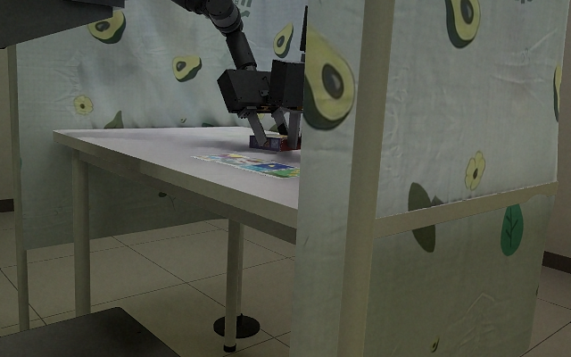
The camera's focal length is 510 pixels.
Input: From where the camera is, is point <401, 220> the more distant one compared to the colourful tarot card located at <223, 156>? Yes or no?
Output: No.
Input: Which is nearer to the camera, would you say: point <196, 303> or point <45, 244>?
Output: Point <45, 244>.
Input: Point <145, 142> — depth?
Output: 113.7 cm.
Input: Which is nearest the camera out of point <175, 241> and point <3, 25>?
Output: Point <3, 25>.
